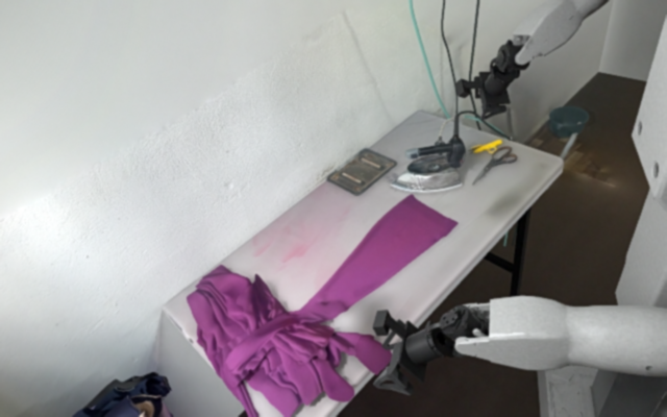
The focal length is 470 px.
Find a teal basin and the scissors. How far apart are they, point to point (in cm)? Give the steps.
Teal basin: at (564, 122), depth: about 280.4 cm
Scissors: at (500, 162), depth: about 154.0 cm
Offset across the image: about 91.2 cm
Depth offset = 280.4 - 154.0 = 126.4 cm
Total distance = sqrt(offset across the image^2 + depth offset^2) = sqrt(91.2^2 + 126.4^2) = 155.9 cm
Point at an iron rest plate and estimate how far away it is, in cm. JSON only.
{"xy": [372, 163], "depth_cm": 165.8}
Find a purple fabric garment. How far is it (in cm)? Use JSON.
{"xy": [276, 383], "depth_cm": 108.5}
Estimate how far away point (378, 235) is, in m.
1.408
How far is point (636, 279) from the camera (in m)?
1.009
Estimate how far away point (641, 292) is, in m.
0.975
